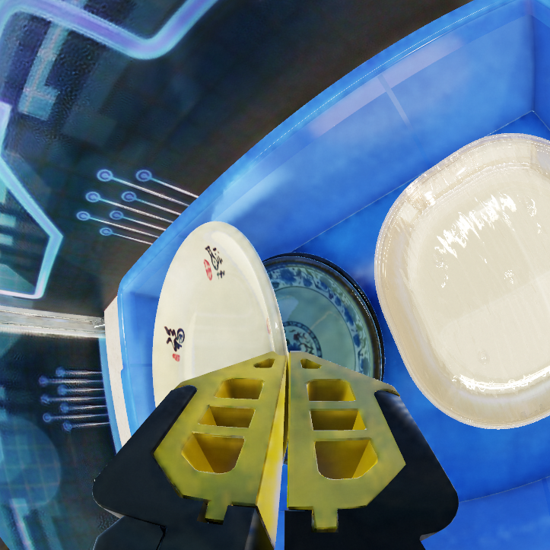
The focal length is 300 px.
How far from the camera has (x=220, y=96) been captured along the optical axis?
0.225 meters

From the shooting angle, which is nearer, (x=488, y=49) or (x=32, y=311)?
(x=488, y=49)

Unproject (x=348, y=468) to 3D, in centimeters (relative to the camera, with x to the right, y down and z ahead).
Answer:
(1.6, 4.1, 5.2)

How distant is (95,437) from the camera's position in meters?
0.456

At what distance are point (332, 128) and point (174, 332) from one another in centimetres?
16.0

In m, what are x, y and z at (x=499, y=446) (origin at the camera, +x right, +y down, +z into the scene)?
(0.129, 0.099, 0.116)

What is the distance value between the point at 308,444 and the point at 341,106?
0.133m

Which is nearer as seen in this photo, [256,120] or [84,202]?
[256,120]

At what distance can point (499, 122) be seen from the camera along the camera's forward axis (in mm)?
134

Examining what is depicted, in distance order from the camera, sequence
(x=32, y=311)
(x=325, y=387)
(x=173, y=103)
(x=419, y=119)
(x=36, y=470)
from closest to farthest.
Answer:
(x=325, y=387) < (x=419, y=119) < (x=173, y=103) < (x=36, y=470) < (x=32, y=311)

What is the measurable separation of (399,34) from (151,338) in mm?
353

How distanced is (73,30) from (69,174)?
153 mm

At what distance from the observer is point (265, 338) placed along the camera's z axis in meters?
0.117

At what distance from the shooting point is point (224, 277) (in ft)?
0.495

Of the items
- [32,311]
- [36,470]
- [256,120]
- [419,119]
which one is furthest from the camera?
[32,311]

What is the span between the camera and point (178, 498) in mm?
32

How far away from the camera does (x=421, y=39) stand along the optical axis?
89 millimetres

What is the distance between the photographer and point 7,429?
0.326m

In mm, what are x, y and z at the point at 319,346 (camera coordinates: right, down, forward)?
(31, 49, 197)

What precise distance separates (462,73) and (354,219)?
0.125 metres

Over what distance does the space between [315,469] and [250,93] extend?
273mm

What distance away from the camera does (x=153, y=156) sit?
0.264 meters

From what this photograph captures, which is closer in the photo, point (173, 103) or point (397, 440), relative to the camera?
point (397, 440)
